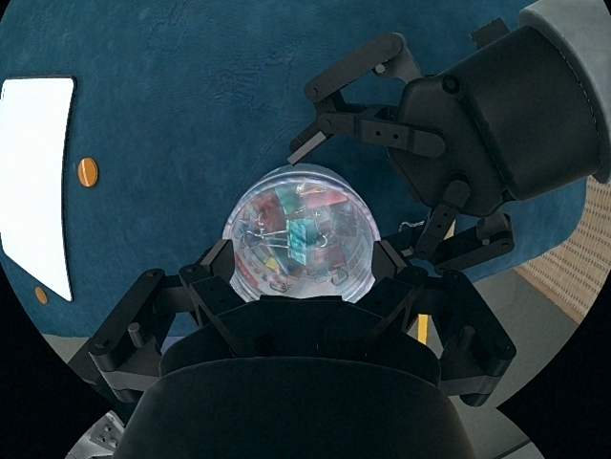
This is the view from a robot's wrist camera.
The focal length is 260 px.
Ignoring sideways offset, the orange disc seen at x=89, y=174 is ahead of the fingertips along the gripper's pointing direction by 6.0cm.
Going by the hand-eye camera, the hand must shift toward the orange disc seen at x=89, y=174 up.
The orange disc seen at x=89, y=174 lies to the gripper's left.
